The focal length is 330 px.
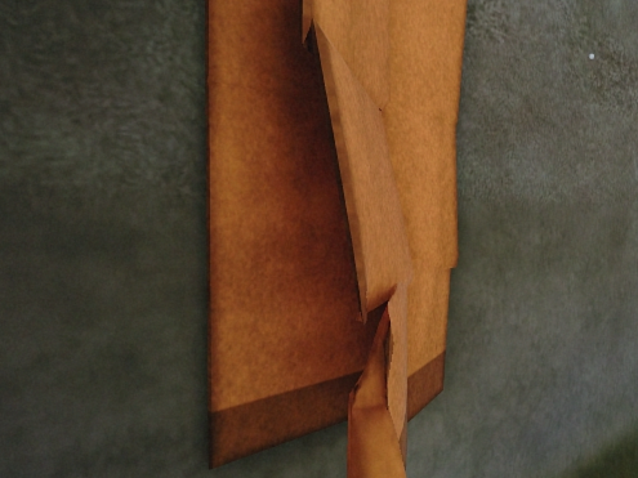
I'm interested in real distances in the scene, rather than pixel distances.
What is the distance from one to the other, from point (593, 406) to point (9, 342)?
15.77 inches

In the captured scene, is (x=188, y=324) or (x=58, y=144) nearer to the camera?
(x=58, y=144)

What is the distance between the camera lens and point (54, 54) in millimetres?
123

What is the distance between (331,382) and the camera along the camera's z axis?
16.6 cm

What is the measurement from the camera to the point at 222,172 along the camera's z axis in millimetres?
139

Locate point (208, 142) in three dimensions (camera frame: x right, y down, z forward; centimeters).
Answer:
(-4.1, -3.9, 13.7)

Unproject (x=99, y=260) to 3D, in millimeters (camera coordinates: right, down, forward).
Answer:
(-75, 7, 133)

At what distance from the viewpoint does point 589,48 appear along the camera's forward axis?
232mm

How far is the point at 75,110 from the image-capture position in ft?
0.414

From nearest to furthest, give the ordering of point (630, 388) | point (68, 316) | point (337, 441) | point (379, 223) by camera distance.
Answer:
point (379, 223) → point (68, 316) → point (337, 441) → point (630, 388)

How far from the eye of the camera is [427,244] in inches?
6.46

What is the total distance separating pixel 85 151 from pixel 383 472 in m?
0.136

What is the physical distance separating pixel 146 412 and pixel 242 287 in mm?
57

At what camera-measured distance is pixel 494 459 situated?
0.225 metres

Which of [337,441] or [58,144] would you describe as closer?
[58,144]

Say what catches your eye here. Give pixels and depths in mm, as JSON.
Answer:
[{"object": "trousers", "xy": [316, 102], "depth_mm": 150}]

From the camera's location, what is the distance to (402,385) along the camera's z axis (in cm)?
12.8

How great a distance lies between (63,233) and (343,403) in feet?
0.447
